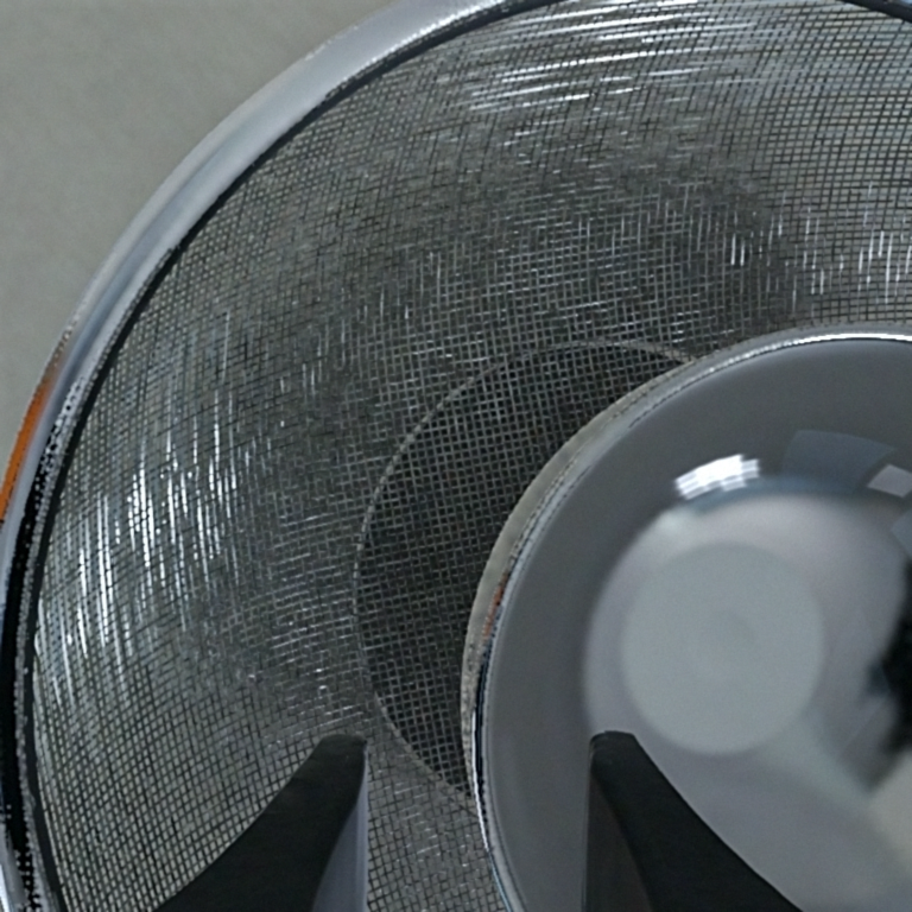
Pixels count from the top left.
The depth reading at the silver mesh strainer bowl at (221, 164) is five inches.
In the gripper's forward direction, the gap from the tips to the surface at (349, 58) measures one inch.
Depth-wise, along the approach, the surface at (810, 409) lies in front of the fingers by three inches.
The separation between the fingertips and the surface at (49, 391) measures three inches.
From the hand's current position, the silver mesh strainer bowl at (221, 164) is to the left.
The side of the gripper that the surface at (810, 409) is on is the right.
